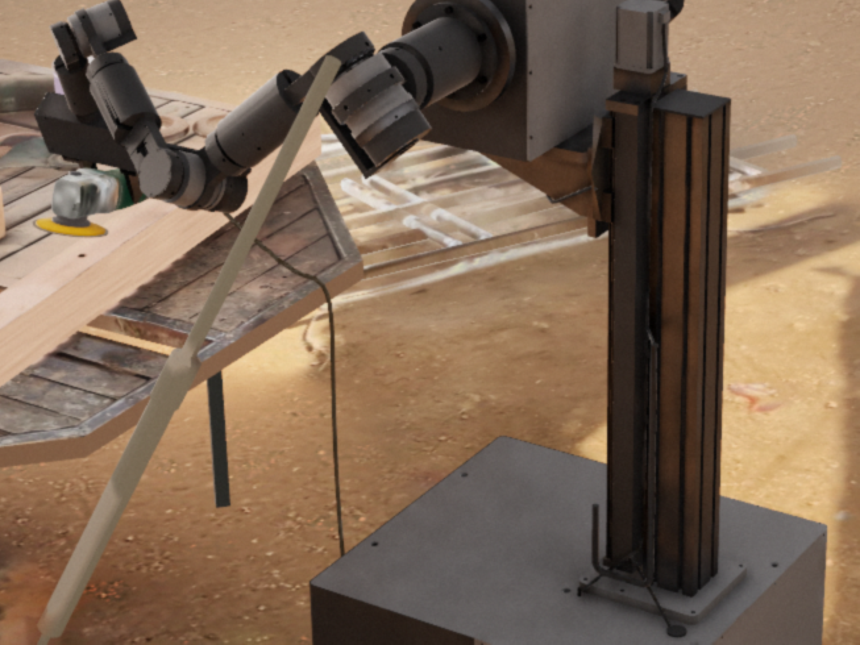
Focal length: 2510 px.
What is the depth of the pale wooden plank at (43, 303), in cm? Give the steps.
Real size: about 10.6 cm
Endpoints: (24, 276), (68, 338)
Size in the image = sqrt((68 - 24)^2 + (338 - 276)^2) = 76 px
Distance from the camera = focal length * real size / size in the image = 2510 * 10.6 / 76 = 350.1 cm
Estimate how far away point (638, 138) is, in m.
3.277
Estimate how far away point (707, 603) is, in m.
3.513
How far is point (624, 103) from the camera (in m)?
3.266
